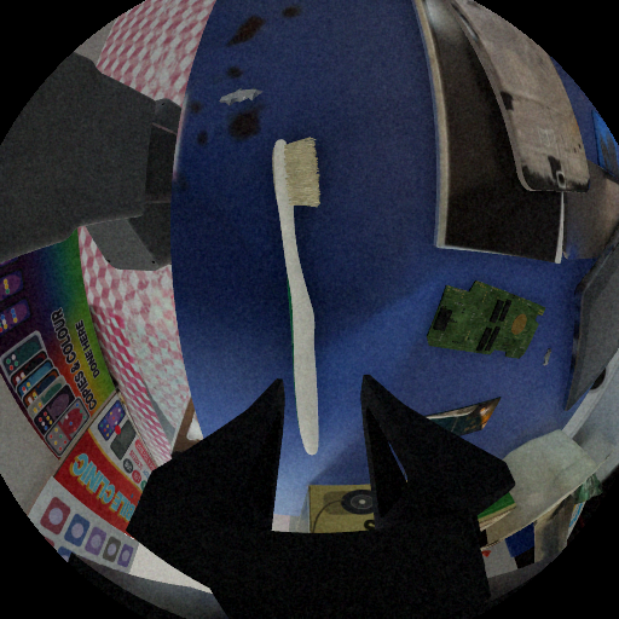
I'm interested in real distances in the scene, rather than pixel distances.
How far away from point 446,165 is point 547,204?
79mm

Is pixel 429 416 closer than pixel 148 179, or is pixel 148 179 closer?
pixel 429 416

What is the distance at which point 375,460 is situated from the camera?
0.263 ft

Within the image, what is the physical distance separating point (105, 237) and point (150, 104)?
436mm

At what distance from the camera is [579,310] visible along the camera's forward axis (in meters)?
0.10

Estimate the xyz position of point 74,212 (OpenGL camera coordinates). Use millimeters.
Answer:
(-212, 88, -130)

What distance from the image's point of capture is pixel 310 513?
15.6 centimetres

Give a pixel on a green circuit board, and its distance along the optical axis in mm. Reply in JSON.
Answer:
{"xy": [492, 322], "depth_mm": 114}

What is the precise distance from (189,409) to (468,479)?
1.17 metres

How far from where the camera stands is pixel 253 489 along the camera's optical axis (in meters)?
0.08

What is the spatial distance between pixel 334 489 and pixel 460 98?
0.972 feet

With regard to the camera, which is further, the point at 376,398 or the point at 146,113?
the point at 146,113

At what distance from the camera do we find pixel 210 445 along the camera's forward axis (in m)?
0.05

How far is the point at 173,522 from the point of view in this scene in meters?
0.03

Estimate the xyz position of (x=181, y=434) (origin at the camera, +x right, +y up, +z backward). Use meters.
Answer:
(-0.540, -0.530, -0.827)

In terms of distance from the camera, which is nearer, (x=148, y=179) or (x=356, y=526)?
(x=356, y=526)

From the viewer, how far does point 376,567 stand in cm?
2.3

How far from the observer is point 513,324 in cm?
11.5
